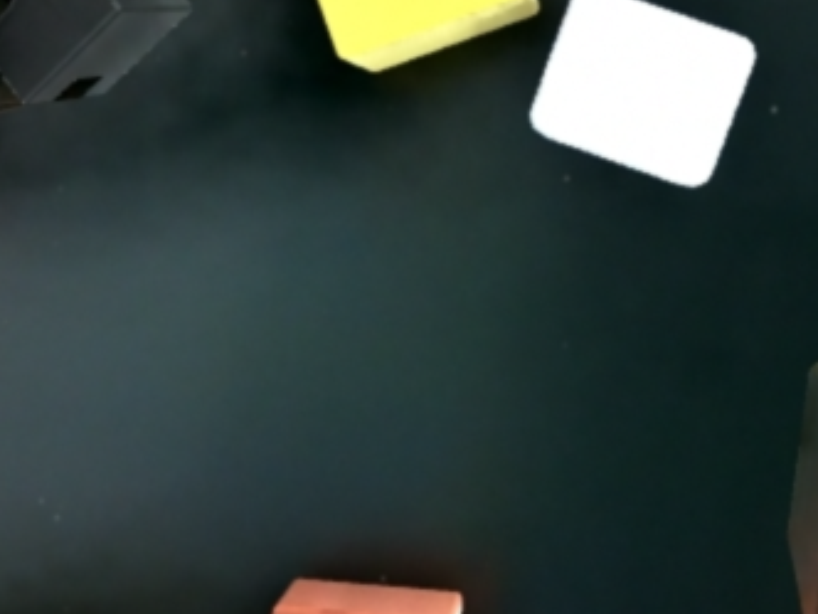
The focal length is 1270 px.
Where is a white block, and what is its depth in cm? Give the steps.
Pixel: (609, 87)
Edge pixels: (551, 53), (731, 117)
Size in the image = √((731 - 551)² + (117 - 53)²) = 191 px
Physical size ≈ 3.2 cm
Distance from the camera = focal length · physical size / size in the image = 1270 · 3.2 / 191 = 21.3 cm
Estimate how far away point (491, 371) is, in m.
0.25
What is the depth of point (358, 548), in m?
0.26
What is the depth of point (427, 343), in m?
0.25
